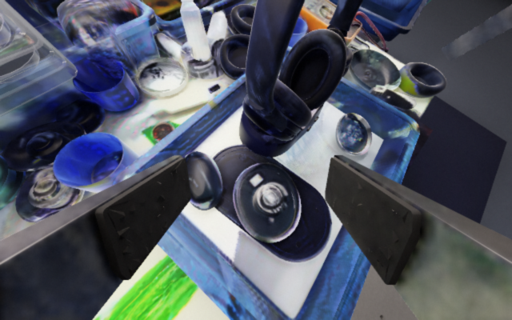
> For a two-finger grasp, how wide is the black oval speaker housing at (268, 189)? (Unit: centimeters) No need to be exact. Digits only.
8
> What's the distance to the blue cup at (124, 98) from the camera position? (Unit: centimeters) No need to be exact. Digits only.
24
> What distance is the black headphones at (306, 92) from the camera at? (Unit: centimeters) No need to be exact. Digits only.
23
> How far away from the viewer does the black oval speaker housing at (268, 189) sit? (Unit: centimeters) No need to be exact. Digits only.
19
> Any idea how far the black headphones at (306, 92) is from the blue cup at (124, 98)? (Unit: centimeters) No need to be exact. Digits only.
27
